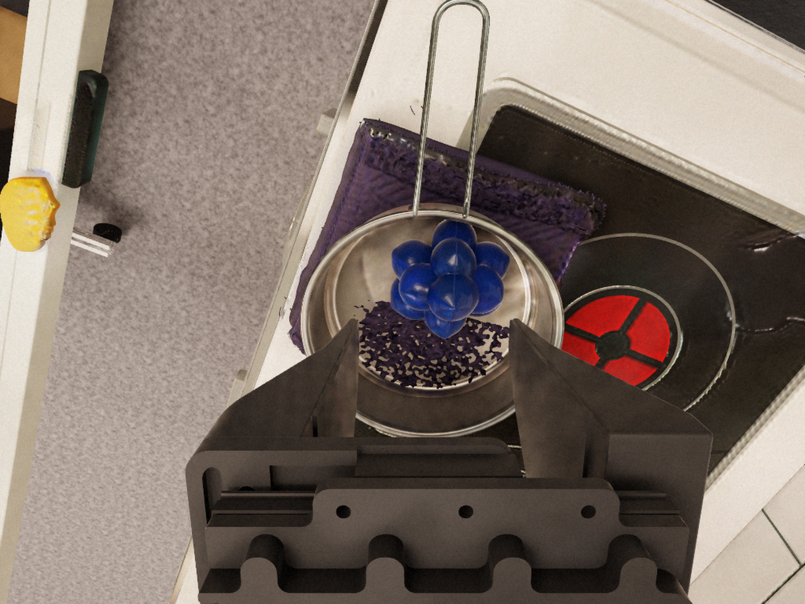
(1) In end-effector terms, how much left/right and up/down until the tool tip points at the point at (463, 392)?
A. right by 1.7cm / down by 4.6cm B. right by 1.7cm / up by 4.6cm
Solution: A. right by 1.7cm / down by 4.6cm
(2) For this frame, decide whether the end effector is aligned with the point at (454, 68) to within 4cm.
A. No B. Yes
Solution: A. No
(3) Fingertips: closer than 5cm to the point at (519, 442)?
A. Yes B. No
Solution: B. No
(4) how far do the fingers have to go forward to get to the point at (463, 392)
A. 2.6cm B. 5.7cm
Solution: B. 5.7cm
